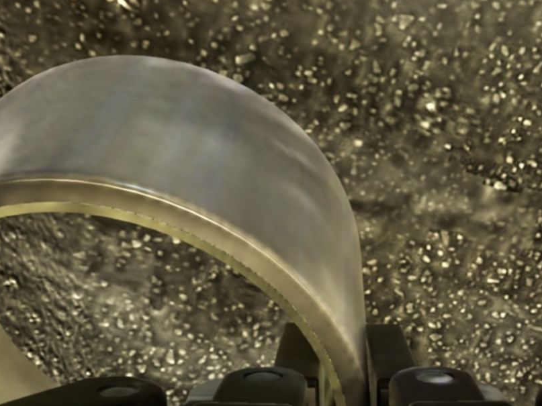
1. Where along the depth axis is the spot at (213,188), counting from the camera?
5.5 inches
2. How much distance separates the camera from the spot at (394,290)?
11.4 inches
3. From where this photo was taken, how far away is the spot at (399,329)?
6.4 inches
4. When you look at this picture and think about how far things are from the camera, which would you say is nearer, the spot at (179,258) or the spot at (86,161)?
The spot at (86,161)
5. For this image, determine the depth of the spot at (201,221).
5.3 inches
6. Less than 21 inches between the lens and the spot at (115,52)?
Yes
